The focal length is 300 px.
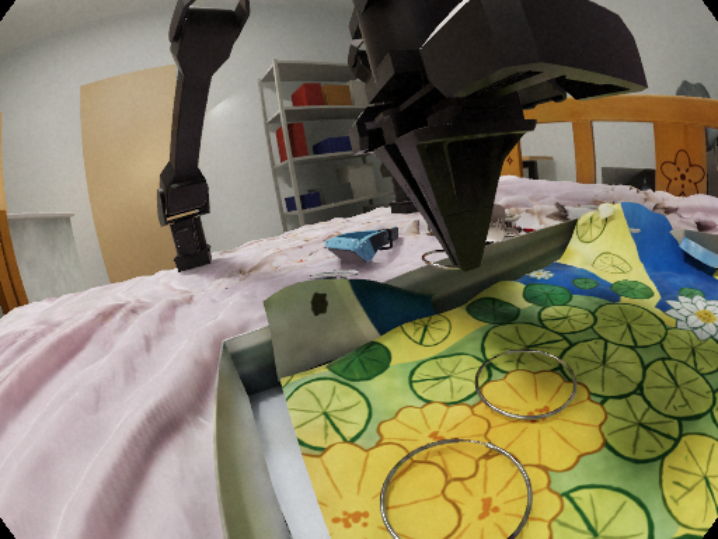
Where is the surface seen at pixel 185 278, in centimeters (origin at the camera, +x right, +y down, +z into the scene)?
(-25.3, 1.3, 39.0)

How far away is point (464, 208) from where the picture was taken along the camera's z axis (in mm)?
127

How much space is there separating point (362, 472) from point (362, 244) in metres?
0.266

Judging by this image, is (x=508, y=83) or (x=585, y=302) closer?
(x=508, y=83)

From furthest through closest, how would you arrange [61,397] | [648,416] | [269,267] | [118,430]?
[269,267]
[61,397]
[118,430]
[648,416]

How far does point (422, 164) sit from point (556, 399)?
0.115m

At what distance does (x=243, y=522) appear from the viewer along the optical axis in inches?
2.05

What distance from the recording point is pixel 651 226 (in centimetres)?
19.2

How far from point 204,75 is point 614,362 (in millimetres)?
461

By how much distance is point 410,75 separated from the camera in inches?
4.08

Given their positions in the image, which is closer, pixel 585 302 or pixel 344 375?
pixel 344 375

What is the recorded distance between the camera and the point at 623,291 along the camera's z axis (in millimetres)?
166

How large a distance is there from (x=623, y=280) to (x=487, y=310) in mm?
134

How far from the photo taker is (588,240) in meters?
0.247

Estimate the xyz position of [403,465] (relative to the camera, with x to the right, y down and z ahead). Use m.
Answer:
(0.016, 0.071, 0.093)

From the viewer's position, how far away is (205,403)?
14.7cm

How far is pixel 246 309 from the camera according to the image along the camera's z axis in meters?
0.248
